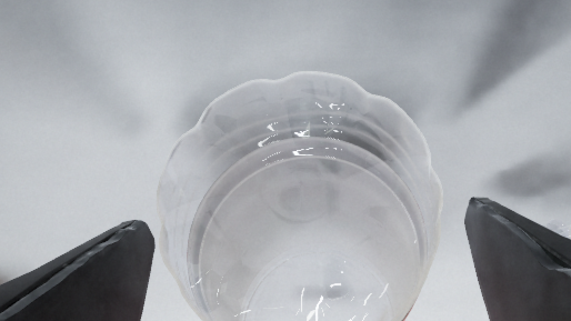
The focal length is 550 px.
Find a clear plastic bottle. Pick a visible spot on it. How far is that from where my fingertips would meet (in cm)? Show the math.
Where the fingertips would meet: pixel (306, 198), depth: about 14.2 cm
Clear plastic bottle: pixel (316, 223), depth: about 11.3 cm
Ahead = object depth - fingertip depth = 11.3 - 14.2 = -2.9 cm
Right of the fingertips: about 0.4 cm
Down from the fingertips: about 0.2 cm
Distance = sqrt(ahead^2 + right^2 + down^2) = sqrt((-2.9)^2 + 0.4^2 + 0.2^2) = 2.9 cm
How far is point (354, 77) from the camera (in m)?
0.139
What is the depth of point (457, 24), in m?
0.124
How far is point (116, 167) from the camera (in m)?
0.171
